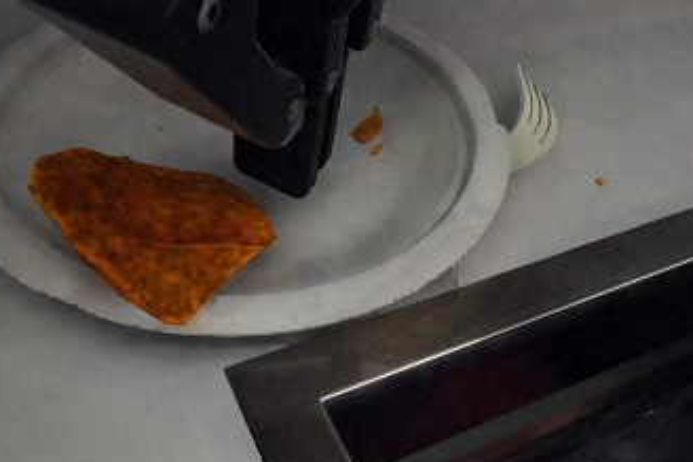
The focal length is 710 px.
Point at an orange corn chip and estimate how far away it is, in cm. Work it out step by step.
Pixel: (184, 243)
Edge pixels: (85, 147), (222, 284)
Size in the image = √((222 - 85)² + (284 - 147)²) = 194 px
True size ≈ 4.2 cm
Depth = focal length · true size / size in the image = 710 · 4.2 / 194 = 15.4 cm
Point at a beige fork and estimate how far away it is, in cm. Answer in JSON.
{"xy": [535, 117], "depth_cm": 22.0}
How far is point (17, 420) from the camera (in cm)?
14.8
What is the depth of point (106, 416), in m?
0.15
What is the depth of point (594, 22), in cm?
27.8
